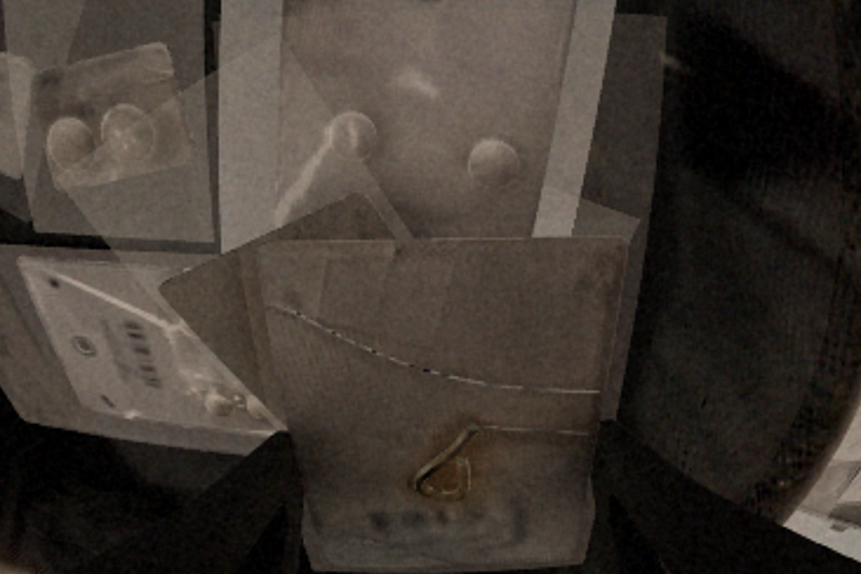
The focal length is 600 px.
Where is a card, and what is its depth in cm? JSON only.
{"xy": [499, 177], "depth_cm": 8.4}
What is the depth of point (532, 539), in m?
0.113
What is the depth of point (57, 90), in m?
0.111
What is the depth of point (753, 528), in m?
0.057
